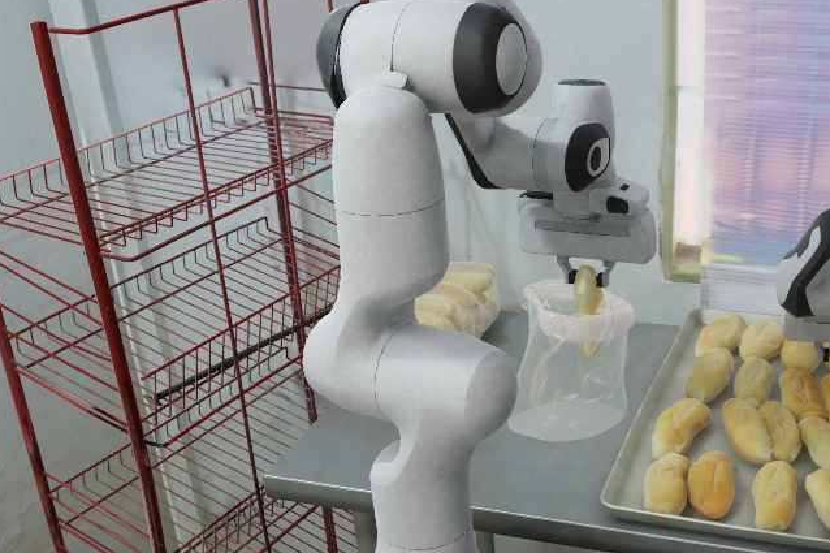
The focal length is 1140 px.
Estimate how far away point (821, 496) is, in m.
1.518
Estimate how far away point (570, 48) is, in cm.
200.7
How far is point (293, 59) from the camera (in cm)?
221.6
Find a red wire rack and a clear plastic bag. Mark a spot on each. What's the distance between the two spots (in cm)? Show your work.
Red wire rack: at (76, 193), depth ≈ 153.1 cm
Clear plastic bag: at (587, 385), depth ≈ 169.7 cm
Offset across the image ≈ 75.3 cm
Depth offset = 169.7 − 153.1 = 16.6 cm
Distance = √(offset across the image² + depth offset²) = √(75.3² + 16.6²) = 77.1 cm
